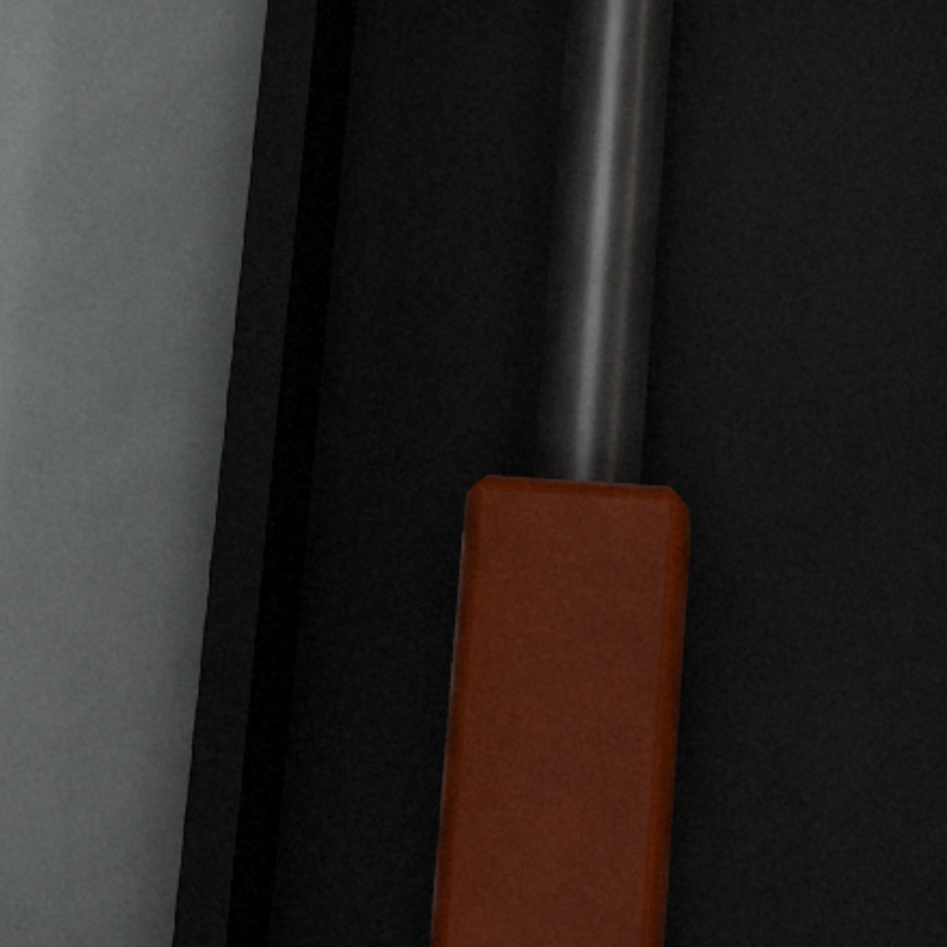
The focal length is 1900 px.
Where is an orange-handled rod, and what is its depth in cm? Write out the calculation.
Pixel: (596, 706)
Endpoints: (483, 477), (674, 493)
Size in pixels = √((674 − 483)² + (493 − 477)²) = 192 px
Real size ≈ 1.4 cm
Depth = focal length × real size / size in pixels = 1900 × 1.4 / 192 = 13.9 cm
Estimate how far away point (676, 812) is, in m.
0.15
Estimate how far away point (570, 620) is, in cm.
13.3
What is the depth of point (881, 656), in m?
0.15
